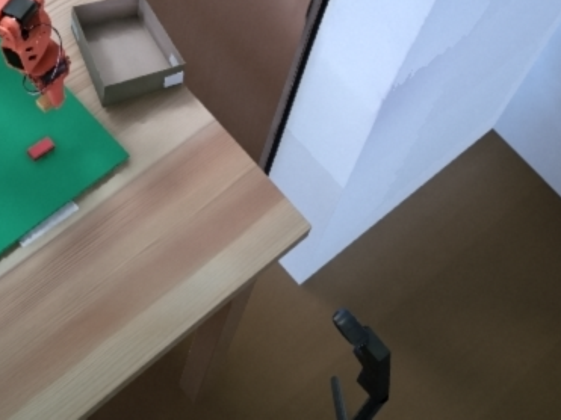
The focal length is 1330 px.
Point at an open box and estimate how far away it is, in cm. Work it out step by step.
Location: (118, 55)
Endpoints: (83, 59), (166, 32)
Size in pixels = √((166 − 83)² + (59 − 32)²) = 87 px
Physical size ≈ 11.3 cm
Depth = focal length × physical size ÷ size in pixels = 1330 × 11.3 ÷ 87 = 172.7 cm
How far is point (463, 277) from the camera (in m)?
2.486
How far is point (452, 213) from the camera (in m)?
2.548
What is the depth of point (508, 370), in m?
2.407
